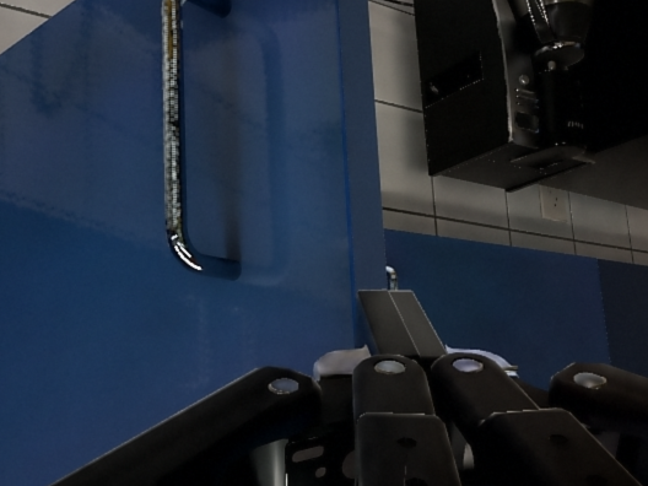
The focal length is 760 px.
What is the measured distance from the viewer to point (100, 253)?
0.320 m

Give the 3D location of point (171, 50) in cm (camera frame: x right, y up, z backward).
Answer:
(-5.3, 6.6, -26.1)

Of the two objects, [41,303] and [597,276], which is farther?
[597,276]

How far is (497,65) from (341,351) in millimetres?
1154

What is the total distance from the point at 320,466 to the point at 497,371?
3.3 centimetres

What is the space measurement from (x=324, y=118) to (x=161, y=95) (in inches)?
3.57

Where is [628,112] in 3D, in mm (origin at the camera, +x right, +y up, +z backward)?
(501, 215, -1321)

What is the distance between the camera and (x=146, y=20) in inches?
12.74

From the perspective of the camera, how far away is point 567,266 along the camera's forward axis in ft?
3.271

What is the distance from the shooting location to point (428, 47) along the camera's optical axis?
1356 mm

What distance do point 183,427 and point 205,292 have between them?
0.169 meters

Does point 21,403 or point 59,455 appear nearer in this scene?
point 59,455

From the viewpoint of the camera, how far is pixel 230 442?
0.106 metres

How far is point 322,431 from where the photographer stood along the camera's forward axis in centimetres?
11.9

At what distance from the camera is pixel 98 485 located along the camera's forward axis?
93 mm

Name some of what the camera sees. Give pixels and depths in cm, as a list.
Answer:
- black coffee machine (493, 135): 121.8 cm

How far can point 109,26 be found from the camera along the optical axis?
1.121 feet

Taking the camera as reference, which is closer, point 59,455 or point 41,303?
point 59,455
